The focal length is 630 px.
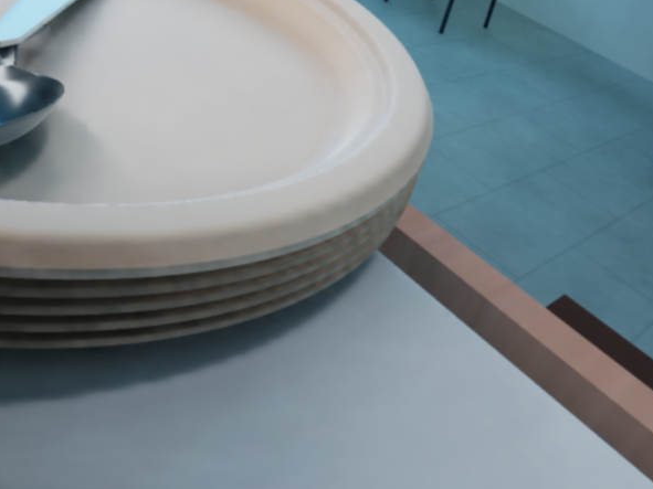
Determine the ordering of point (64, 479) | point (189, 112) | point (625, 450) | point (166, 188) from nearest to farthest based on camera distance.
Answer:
point (64, 479), point (166, 188), point (189, 112), point (625, 450)

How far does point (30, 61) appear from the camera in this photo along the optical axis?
0.18m

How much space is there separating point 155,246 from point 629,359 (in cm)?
19.2

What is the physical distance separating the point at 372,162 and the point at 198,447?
0.07 meters

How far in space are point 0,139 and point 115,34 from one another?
3.58 inches

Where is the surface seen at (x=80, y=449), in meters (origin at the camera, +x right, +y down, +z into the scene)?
(-0.045, 0.038, 0.116)

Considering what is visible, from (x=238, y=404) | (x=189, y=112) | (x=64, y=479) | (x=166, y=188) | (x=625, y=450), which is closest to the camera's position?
(x=64, y=479)

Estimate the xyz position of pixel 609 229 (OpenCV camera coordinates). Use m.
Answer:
(0.894, -0.048, 1.995)

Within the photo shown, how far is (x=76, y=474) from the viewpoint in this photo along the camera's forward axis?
11.2cm

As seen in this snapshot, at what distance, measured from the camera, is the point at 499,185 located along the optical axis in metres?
2.05

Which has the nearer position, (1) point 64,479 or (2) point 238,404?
(1) point 64,479

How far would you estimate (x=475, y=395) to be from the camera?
0.486 ft

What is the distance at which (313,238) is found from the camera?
12.9 cm

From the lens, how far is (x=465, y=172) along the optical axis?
2.06 m

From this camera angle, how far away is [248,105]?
194 mm

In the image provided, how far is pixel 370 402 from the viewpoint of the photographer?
0.14m

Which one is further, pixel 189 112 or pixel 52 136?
pixel 189 112

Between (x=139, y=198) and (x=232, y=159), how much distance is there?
31mm

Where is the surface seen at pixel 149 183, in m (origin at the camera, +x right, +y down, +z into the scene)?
(-0.042, -0.014, 0.151)

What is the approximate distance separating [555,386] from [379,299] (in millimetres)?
101

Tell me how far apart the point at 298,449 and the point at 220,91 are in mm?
117

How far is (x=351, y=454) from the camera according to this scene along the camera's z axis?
0.420ft
